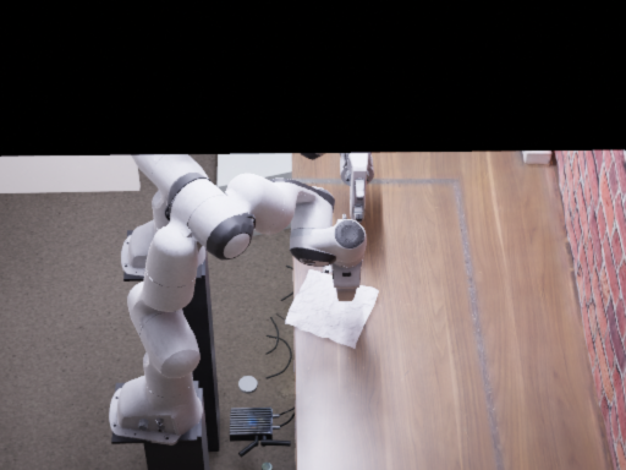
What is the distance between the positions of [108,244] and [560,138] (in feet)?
10.708

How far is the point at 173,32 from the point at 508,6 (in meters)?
0.450

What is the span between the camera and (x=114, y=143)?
168.1 centimetres

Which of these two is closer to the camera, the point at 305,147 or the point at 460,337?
the point at 305,147

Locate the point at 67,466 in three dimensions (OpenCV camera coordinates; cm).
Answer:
(-75.8, 71.7, 418.5)

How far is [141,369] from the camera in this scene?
14.535 ft

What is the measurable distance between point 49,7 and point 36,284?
2951 mm

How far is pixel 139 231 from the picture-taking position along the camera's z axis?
355.8cm

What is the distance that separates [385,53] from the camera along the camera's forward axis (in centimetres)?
175.6

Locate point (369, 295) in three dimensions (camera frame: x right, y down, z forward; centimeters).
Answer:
(14.8, 15.7, 351.8)

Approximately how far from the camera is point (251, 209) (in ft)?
9.390

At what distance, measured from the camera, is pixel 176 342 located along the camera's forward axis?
2.947 meters

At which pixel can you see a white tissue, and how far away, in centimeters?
(318, 304), 350.4 centimeters

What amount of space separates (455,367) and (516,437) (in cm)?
24.3

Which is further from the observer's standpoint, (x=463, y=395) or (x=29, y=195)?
(x=29, y=195)

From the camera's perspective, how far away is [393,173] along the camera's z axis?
3.821 m

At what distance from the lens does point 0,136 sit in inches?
65.63

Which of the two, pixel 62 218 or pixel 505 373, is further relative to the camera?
pixel 62 218
